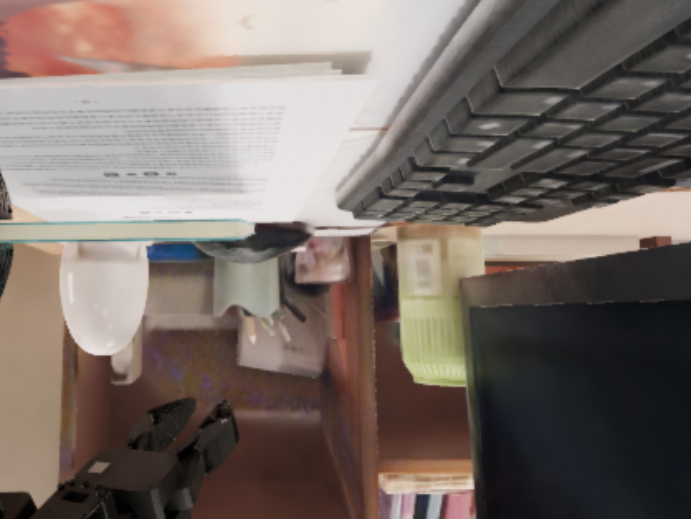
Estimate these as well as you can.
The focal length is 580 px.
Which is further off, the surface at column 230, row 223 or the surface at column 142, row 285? surface at column 142, row 285
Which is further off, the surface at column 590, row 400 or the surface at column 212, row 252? surface at column 212, row 252
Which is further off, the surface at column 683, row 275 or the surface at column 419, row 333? surface at column 419, row 333
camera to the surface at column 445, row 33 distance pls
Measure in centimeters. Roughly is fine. 20
